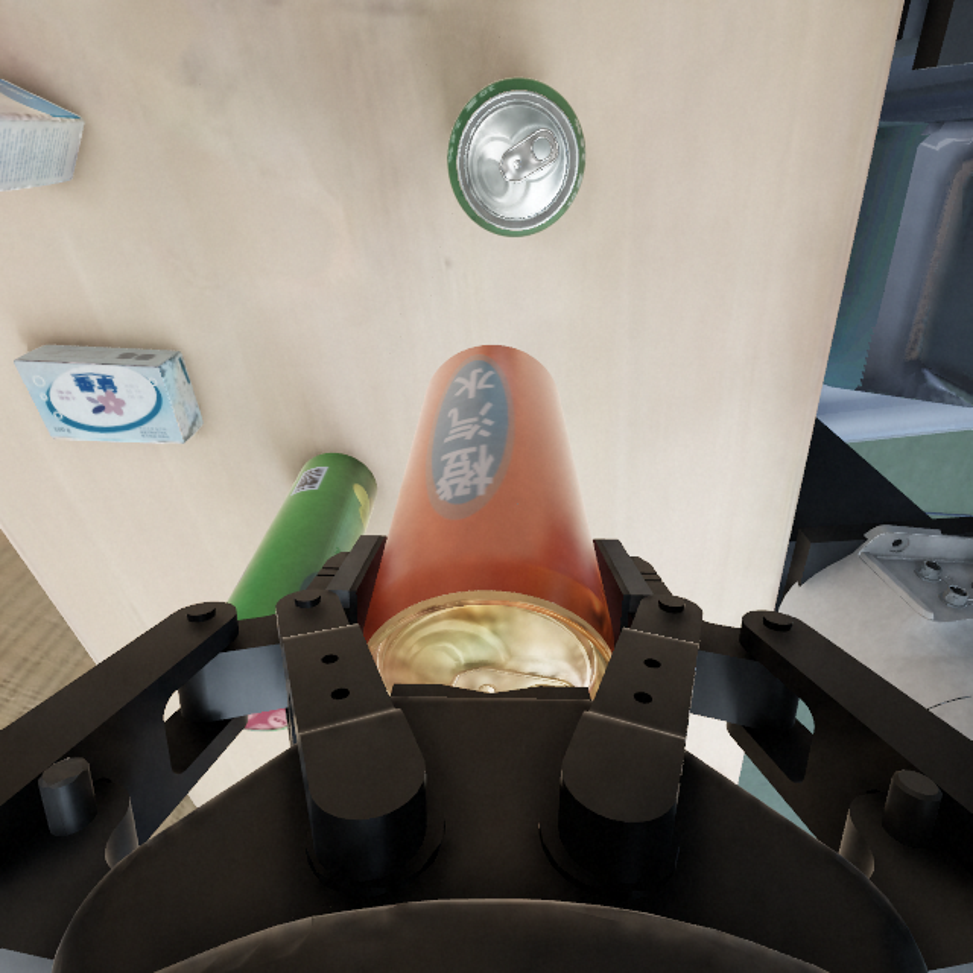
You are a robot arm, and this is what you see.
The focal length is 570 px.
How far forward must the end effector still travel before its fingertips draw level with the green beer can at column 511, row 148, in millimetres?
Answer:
139 millimetres
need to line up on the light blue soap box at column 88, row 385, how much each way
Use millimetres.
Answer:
left by 281 millimetres, up by 27 millimetres
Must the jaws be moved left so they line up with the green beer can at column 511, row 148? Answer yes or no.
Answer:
no
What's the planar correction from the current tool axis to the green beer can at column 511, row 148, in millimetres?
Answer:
right by 10 millimetres, up by 142 millimetres
